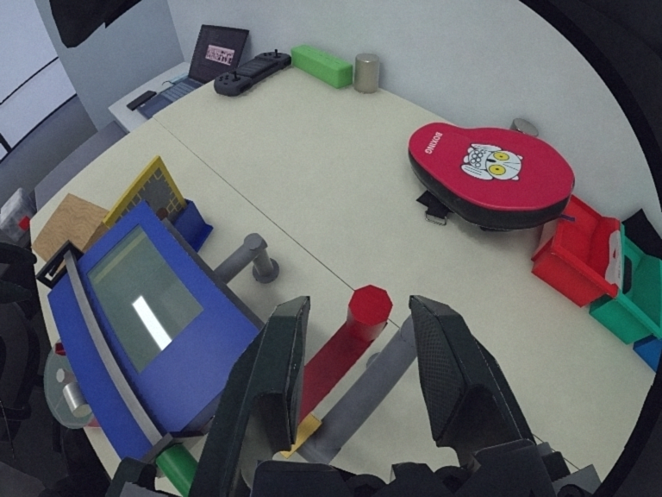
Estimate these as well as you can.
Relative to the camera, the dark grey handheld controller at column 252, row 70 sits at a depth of 60.2 cm.
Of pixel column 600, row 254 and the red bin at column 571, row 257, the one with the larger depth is pixel column 600, row 254.
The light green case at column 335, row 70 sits 54.2 cm from the camera.
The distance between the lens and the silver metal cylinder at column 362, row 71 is 52.8 cm.
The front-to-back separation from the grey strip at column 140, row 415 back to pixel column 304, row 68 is 51.9 cm.
